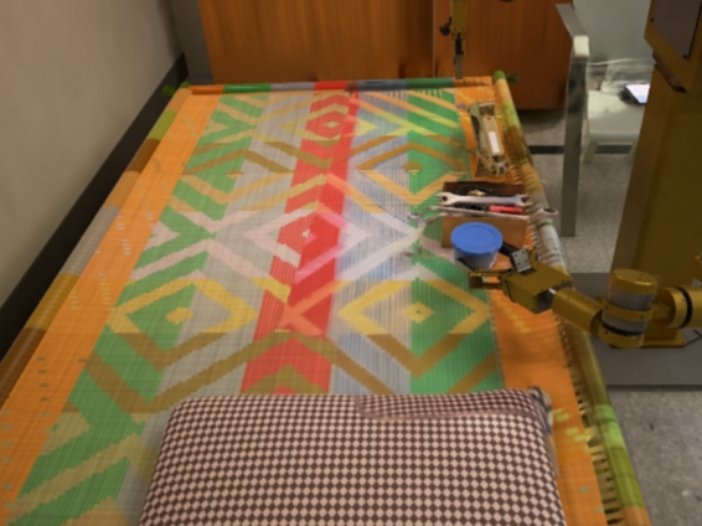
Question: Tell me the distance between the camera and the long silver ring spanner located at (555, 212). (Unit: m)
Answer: 1.36

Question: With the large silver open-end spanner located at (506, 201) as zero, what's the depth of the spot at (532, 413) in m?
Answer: -0.41

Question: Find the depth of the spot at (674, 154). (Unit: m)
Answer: 1.42

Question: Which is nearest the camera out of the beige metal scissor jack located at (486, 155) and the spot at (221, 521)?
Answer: spot at (221, 521)

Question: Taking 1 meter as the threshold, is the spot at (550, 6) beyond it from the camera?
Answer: yes

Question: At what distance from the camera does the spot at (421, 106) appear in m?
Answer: 2.06

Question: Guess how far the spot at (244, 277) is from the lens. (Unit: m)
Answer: 1.45

